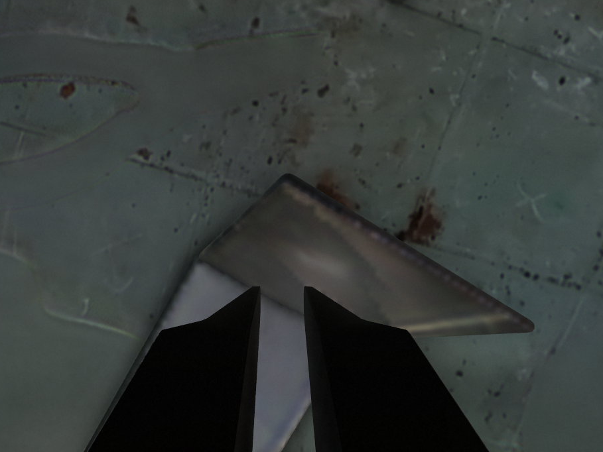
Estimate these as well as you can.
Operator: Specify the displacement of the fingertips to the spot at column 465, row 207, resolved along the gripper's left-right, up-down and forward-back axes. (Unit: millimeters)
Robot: 87 mm right, 5 mm up, 90 mm forward
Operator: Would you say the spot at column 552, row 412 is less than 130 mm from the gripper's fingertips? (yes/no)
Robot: no
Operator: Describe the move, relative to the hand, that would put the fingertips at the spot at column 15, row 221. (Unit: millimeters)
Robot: 118 mm left, 1 mm up, 80 mm forward
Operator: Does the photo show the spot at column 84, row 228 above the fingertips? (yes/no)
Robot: yes
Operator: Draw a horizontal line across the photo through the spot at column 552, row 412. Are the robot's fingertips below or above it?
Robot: above
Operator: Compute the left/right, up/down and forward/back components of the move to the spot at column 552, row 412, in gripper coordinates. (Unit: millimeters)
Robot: 146 mm right, 108 mm down, 98 mm forward
